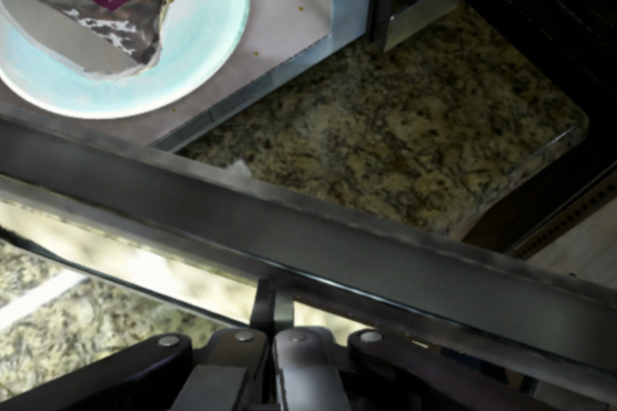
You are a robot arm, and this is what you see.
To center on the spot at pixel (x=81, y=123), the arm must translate left.
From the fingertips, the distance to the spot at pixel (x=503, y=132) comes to 0.406 meters.
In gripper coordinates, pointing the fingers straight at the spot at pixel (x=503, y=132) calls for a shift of 0.215 meters right and 0.032 meters up.
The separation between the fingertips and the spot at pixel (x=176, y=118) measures 0.324 meters.
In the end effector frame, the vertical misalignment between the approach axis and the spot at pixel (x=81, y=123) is 0.043 meters up.
